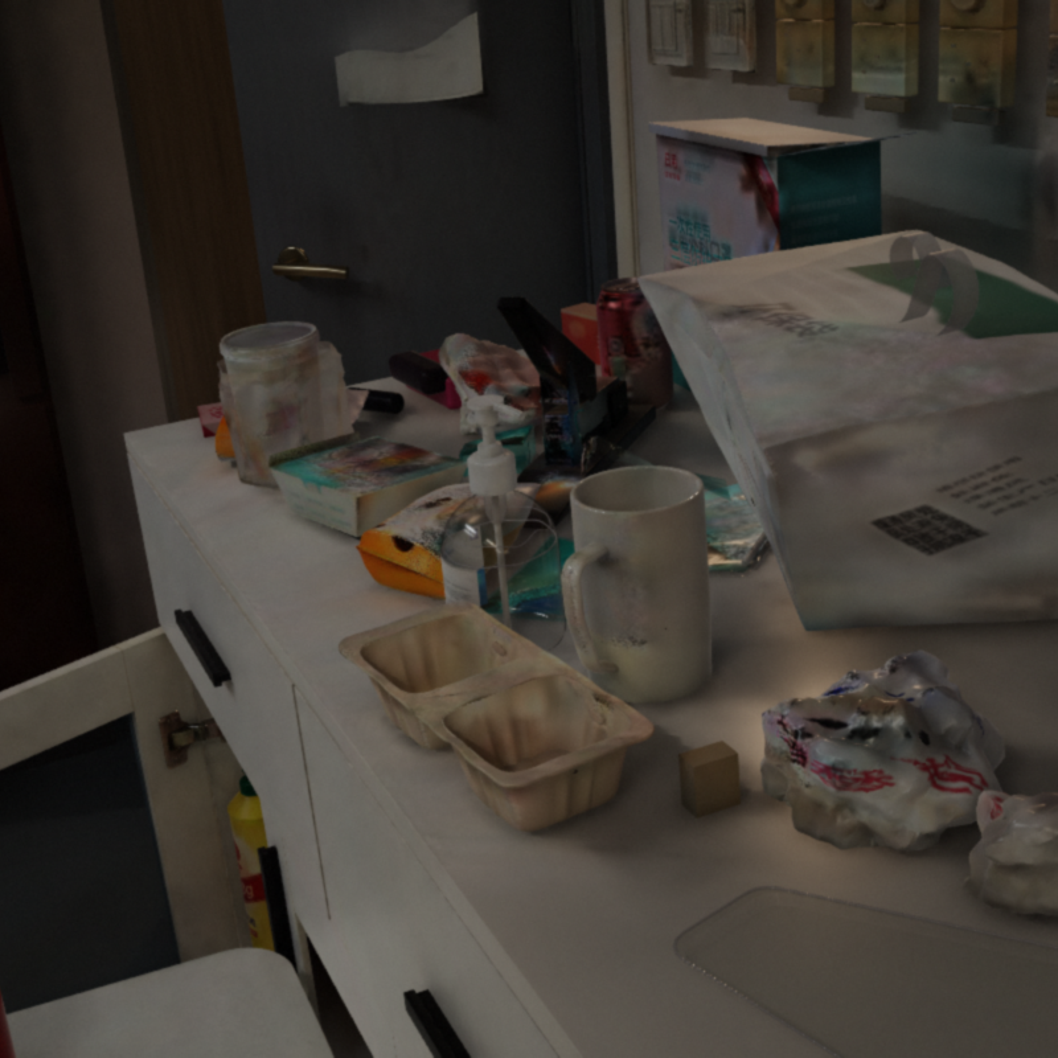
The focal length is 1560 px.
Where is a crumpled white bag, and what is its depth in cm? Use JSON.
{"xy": [848, 784], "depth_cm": 73.2}
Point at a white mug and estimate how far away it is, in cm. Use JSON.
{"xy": [615, 603], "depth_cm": 90.0}
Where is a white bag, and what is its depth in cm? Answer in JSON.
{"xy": [836, 427], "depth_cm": 88.4}
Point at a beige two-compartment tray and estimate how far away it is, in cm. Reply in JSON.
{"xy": [483, 700], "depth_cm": 85.3}
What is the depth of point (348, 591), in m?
1.125
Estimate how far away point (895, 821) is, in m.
0.748
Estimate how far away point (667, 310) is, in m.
1.068
